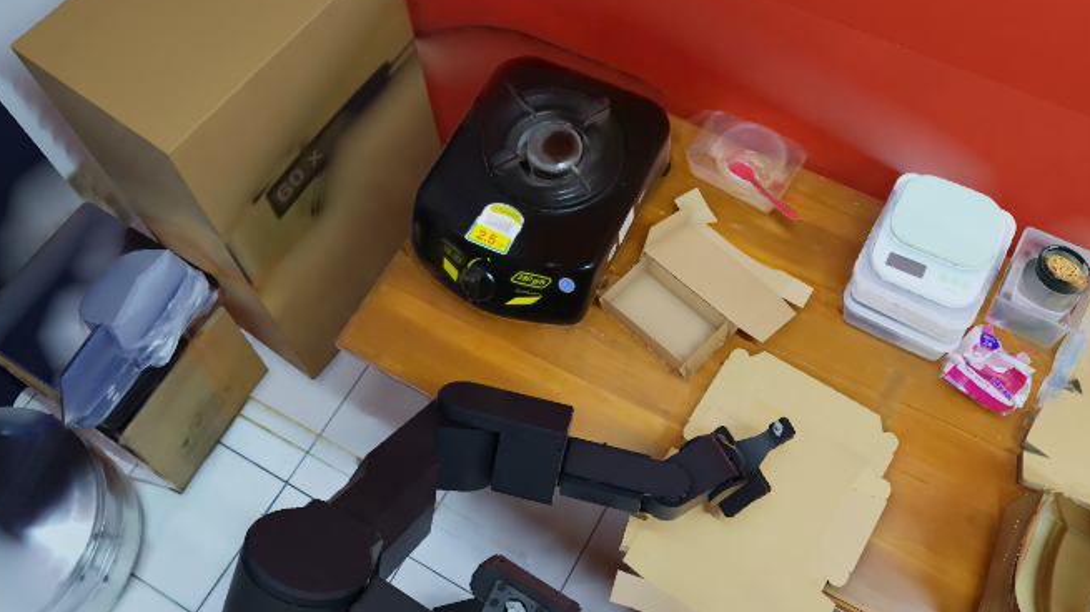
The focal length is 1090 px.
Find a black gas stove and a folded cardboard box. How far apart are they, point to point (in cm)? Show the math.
Black gas stove: pixel (476, 265), depth ≈ 159.7 cm
Folded cardboard box: pixel (1070, 557), depth ≈ 137.0 cm
Gap across the image ≈ 84.4 cm
Depth gap = 159.7 - 137.0 = 22.7 cm
Straight-line distance = √(gap across the image² + depth gap²) = √(84.4² + 22.7²) = 87.4 cm
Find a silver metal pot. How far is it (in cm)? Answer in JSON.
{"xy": [0, 496], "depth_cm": 202.3}
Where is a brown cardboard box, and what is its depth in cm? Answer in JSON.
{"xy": [698, 330], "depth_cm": 162.8}
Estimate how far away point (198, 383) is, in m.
2.195
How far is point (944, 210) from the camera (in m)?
1.529
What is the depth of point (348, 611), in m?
0.954
